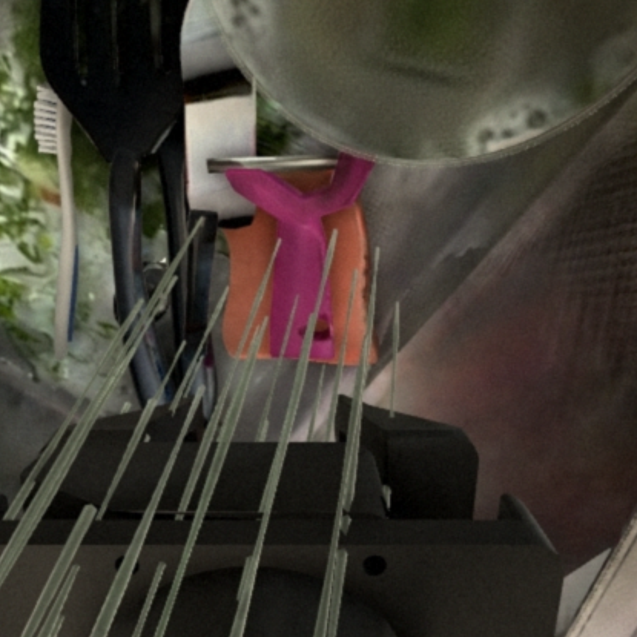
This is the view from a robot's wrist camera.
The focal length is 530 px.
[request] From the tips of the fingers, how far forward along the approach axis is the white toothbrush @ (48,135)? A rough figure will do. Write numbers in words.
[reply] four inches
[request] Left or right: which way must the jaws travel to line up with the white toothbrush @ (48,135)?
[reply] left
[request] Looking at the image, does the spot at pixel (504,117) sit to the right of the end effector?
[reply] yes
[request] Estimate the distance between the camera and the spot at pixel (504,117). A rough figure will do. Write numbers in words.
[reply] eight inches
[request] Given the wrist camera frame, should the end effector be moved up or down to point directly at the white toothbrush @ (48,135)?
[reply] up
[request] Tool tip moves 2 inches along its heading. Still short of the spot at pixel (158,63) afterwards?
[reply] yes
